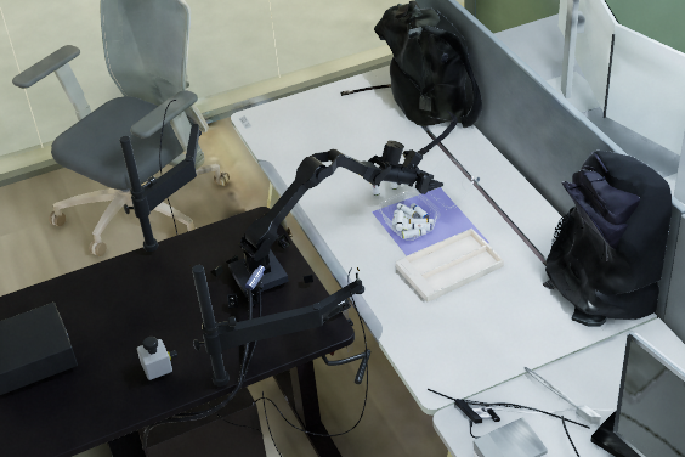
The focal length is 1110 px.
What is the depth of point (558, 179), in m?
3.58
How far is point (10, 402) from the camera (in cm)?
307.4
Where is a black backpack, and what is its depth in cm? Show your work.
Pixel: (588, 255)
Edge pixels: (594, 326), (622, 154)
Span in pixels = √((622 - 594)² + (326 - 154)²) = 174 px
Physical span ≈ 51.5 cm
Depth = focal length · physical span / span in pixels = 1110 · 51.5 / 174 = 328.5 cm
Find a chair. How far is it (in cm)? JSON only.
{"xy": [157, 62], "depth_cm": 453.0}
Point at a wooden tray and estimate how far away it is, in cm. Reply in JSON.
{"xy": [465, 264], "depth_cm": 344.9}
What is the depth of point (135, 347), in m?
3.22
